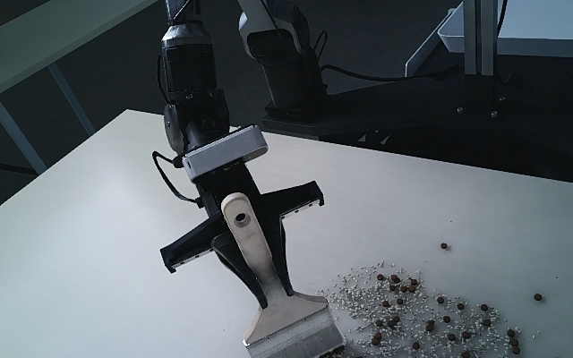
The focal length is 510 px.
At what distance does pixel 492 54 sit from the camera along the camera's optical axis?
694 millimetres

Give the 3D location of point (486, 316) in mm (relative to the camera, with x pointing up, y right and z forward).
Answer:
(-144, 210, 532)

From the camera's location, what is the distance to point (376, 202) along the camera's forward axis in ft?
2.314

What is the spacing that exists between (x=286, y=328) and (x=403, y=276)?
0.560 ft

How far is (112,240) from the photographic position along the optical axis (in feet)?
2.593

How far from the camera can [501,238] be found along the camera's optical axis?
1.984 feet

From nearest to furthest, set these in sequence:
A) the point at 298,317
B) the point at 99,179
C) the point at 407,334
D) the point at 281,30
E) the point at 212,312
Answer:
the point at 298,317 < the point at 407,334 < the point at 212,312 < the point at 281,30 < the point at 99,179

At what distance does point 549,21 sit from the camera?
97.1 cm

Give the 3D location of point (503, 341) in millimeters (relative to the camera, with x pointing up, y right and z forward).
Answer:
(-163, 218, 508)

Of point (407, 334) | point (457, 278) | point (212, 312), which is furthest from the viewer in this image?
point (212, 312)

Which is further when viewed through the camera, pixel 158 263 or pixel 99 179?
pixel 99 179

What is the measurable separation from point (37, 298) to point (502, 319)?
2.039ft

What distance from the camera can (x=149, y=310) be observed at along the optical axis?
2.164ft

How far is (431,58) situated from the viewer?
1.012m

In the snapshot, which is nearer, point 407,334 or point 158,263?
point 407,334

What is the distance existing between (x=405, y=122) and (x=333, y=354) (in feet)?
1.323

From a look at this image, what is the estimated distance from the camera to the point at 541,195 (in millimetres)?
640

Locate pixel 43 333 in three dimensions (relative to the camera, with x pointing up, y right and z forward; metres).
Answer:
(-0.206, -0.325, 0.676)

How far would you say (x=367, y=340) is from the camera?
0.544 meters

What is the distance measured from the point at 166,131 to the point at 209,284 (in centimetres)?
21.7

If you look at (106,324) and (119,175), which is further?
(119,175)

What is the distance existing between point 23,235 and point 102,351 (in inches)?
13.42

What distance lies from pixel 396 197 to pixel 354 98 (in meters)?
0.246
